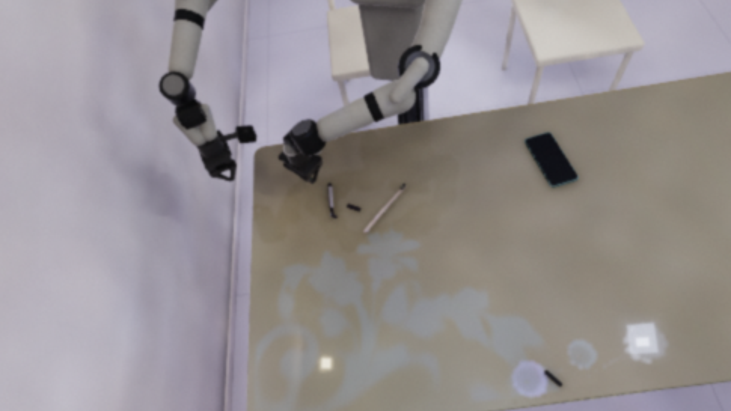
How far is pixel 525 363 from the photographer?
0.998 meters

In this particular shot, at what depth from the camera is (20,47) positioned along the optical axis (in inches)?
39.53

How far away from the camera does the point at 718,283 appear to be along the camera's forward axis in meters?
1.023

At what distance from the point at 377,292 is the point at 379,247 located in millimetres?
120

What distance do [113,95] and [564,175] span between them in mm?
1262

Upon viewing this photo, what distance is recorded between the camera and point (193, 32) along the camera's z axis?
3.376ft

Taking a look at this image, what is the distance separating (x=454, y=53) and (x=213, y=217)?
5.058 feet

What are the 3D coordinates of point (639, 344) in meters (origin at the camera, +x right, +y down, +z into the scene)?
(0.596, 0.301, 0.985)

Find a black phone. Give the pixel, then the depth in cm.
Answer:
(555,160), 122.4 cm

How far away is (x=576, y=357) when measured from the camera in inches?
38.95

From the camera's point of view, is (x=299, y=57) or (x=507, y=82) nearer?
(x=507, y=82)

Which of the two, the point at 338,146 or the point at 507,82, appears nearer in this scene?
the point at 338,146

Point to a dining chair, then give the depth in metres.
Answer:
[588,29], 1.834 metres

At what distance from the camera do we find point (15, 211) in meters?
0.927

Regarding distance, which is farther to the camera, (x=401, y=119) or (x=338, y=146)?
(x=401, y=119)

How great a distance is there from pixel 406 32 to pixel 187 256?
3.431 ft

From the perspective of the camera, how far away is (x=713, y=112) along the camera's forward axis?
1.242m

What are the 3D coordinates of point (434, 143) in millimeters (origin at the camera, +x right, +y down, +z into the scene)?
(200, -177, 1315)

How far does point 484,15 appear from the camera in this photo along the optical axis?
8.585 ft
